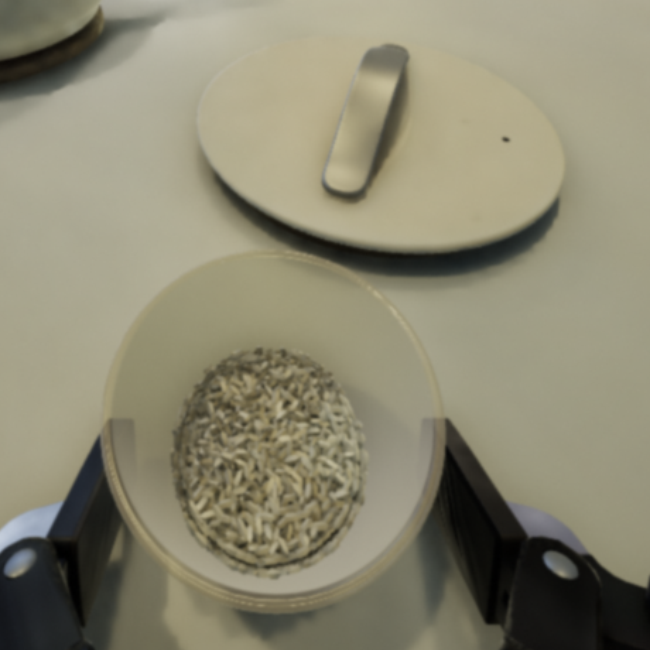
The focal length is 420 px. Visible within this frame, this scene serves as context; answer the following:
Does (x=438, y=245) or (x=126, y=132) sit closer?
(x=438, y=245)

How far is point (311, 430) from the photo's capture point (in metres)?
0.141

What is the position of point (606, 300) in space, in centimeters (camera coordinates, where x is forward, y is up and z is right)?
(20.1, 2.1, 11.2)

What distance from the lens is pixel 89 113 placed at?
0.705ft

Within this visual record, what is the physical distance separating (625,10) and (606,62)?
4.93 inches

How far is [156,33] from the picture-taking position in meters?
0.269

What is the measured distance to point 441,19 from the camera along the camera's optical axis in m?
0.325

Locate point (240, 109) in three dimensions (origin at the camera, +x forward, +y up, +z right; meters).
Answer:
(0.207, 0.127, -0.049)

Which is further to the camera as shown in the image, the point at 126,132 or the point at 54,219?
the point at 126,132

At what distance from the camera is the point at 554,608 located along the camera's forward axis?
93mm

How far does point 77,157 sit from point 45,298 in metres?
0.093

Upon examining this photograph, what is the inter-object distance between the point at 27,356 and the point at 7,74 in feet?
0.708

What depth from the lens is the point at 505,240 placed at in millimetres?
209

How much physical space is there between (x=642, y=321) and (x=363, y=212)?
0.383 feet

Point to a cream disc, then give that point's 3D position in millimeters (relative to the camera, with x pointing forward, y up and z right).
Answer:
(413,192), at (192, 68, 38)

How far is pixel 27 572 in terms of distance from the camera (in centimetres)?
8.3

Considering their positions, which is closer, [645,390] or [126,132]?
[645,390]

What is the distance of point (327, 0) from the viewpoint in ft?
1.070
